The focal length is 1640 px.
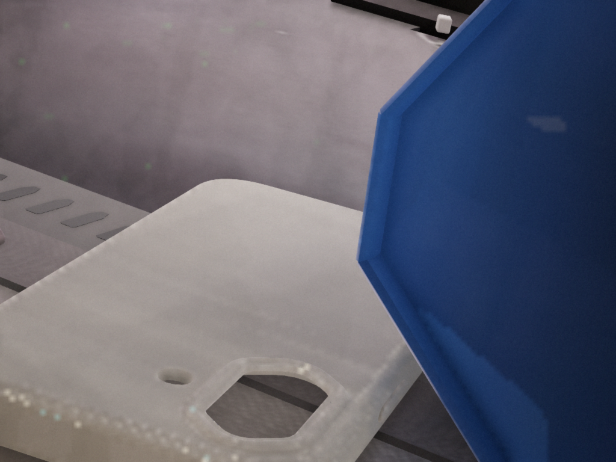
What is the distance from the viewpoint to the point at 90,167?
0.458 metres

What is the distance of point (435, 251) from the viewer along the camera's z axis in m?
0.300

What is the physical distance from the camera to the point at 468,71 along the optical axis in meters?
0.290

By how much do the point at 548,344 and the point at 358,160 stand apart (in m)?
0.229

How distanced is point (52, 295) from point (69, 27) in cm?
31.0

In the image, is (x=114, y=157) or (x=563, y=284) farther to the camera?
(x=114, y=157)

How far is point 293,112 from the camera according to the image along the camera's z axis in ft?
1.837

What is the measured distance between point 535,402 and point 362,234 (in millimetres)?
44

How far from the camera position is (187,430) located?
0.279 metres

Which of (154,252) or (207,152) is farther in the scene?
(207,152)

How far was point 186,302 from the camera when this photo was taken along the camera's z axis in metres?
0.333

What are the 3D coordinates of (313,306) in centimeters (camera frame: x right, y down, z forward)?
(0.1, 1.6, 34.5)

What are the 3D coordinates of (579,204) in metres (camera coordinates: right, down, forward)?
(0.047, -0.005, 0.286)

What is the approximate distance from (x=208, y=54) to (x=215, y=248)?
0.262 m

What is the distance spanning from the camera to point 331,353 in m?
0.322

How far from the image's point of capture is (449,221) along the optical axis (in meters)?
0.297

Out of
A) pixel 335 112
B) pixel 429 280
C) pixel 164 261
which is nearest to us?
pixel 429 280

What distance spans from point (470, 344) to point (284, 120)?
0.257m

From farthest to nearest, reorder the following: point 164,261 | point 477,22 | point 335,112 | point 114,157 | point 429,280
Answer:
point 335,112, point 114,157, point 164,261, point 429,280, point 477,22

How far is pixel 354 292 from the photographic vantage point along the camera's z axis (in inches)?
14.07

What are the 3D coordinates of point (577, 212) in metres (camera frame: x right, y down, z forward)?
(0.047, -0.003, 0.286)

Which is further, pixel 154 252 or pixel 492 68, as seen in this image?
pixel 154 252

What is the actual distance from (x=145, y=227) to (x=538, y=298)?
11.2 cm
